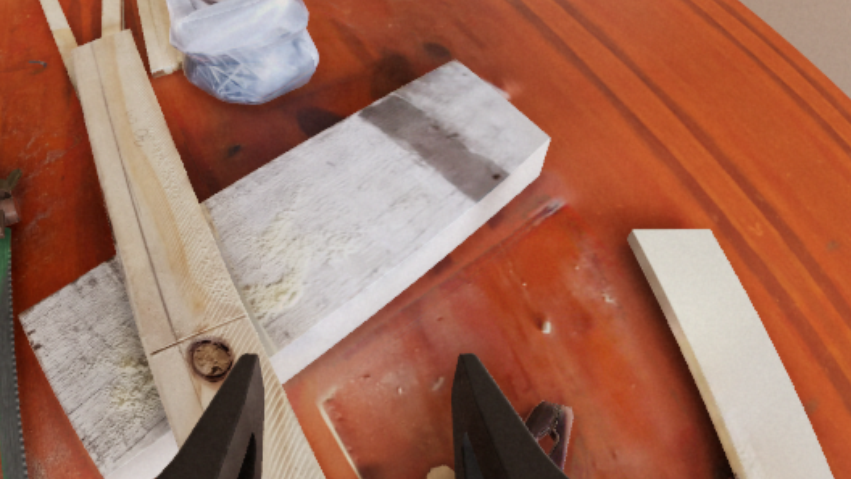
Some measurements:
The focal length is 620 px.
Question: Looking down the gripper's axis, how far ahead of the tips is the grey weathered plank seen at (357, 250)?
Answer: Roughly 14.3 centimetres ahead of the tips.

Question: Looking down the gripper's axis, how far ahead of the tips is the green grey saw blade seen at (5, 383)?
Answer: Roughly 8.3 centimetres ahead of the tips.

Question: Looking down the gripper's axis, how far ahead of the tips is the wooden board seen at (137, 162)?
Answer: Roughly 20.4 centimetres ahead of the tips.

